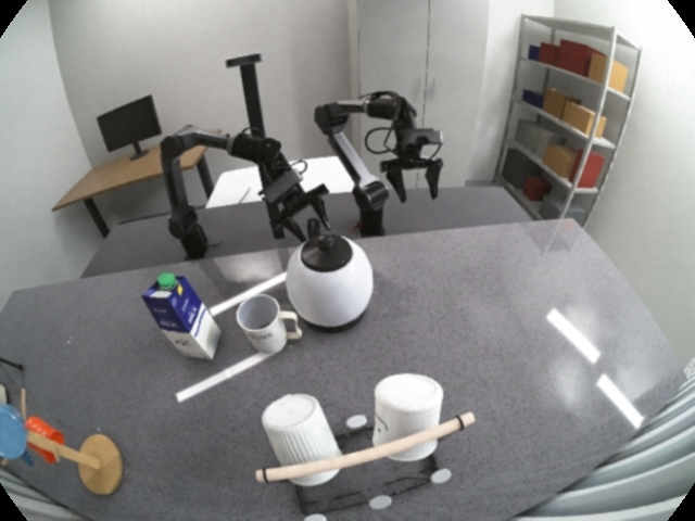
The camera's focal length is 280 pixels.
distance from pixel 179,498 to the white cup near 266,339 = 35.3 cm
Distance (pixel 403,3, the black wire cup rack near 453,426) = 199.6 cm
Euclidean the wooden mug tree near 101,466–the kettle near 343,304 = 60.9 cm
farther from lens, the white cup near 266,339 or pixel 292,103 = Pixel 292,103
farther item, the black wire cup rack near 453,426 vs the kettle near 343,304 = The kettle
